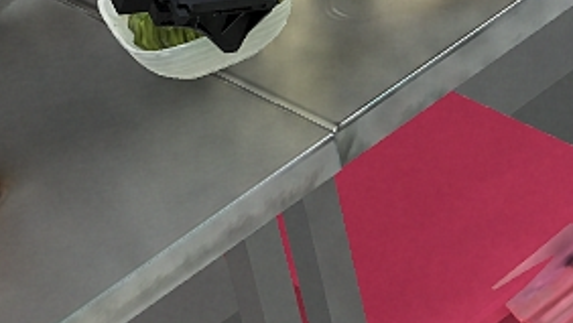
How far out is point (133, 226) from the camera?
6.718ft

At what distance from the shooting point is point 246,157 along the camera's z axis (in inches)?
82.44

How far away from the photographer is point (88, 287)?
1995 mm

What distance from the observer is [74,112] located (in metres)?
2.194

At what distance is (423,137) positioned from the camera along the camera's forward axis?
2.613 metres

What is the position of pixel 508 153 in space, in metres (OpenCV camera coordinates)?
(0.219, -0.008, 2.563)

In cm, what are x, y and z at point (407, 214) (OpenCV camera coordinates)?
(11.7, 5.1, 251.5)

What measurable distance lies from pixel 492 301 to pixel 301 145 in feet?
1.213

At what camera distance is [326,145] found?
2095 millimetres

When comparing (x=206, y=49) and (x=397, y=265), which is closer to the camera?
(x=206, y=49)

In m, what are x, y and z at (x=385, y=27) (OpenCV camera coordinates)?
(0.084, -0.114, 2.209)

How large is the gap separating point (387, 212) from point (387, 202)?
16 millimetres

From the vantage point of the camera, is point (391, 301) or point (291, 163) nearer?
point (291, 163)

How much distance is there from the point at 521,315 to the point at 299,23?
36.0 cm

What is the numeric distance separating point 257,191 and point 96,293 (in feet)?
0.530

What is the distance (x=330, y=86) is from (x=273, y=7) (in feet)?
0.552

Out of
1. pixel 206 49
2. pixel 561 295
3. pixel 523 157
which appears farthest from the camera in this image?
pixel 523 157

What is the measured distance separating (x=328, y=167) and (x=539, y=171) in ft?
1.554

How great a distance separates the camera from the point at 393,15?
7.289 feet

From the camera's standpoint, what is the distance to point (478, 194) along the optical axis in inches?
99.20

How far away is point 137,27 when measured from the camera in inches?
83.62

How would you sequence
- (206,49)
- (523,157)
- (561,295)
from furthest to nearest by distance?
(523,157) > (561,295) > (206,49)
